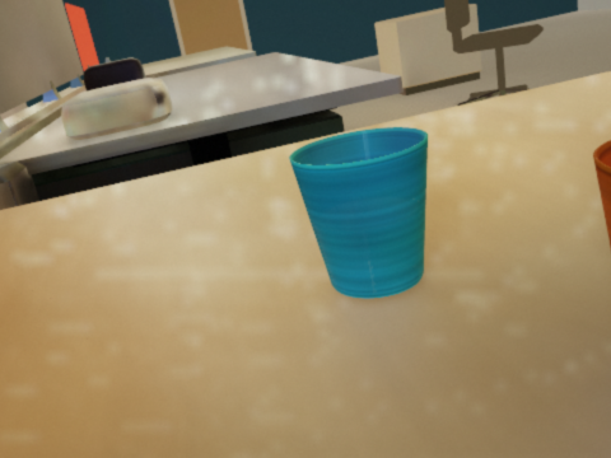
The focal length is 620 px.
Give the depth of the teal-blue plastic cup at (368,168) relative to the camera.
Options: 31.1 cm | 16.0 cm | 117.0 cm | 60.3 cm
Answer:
31.1 cm
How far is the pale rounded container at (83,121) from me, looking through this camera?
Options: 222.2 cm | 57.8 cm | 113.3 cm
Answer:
113.3 cm
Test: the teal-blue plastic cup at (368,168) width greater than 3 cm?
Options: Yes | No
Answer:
Yes
